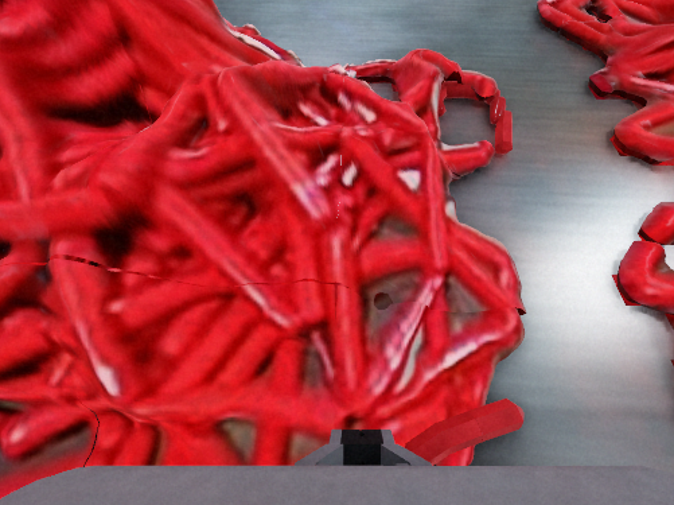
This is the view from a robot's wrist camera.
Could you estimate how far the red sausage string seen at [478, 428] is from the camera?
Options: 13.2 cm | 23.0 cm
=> 13.2 cm
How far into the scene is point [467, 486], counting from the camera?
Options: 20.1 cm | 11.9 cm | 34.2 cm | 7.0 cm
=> 7.0 cm
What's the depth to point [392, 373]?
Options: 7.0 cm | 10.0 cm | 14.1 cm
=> 14.1 cm
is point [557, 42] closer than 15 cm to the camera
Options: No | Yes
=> No
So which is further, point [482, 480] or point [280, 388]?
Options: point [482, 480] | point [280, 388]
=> point [280, 388]
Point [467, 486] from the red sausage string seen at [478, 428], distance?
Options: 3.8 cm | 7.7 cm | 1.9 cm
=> 7.7 cm
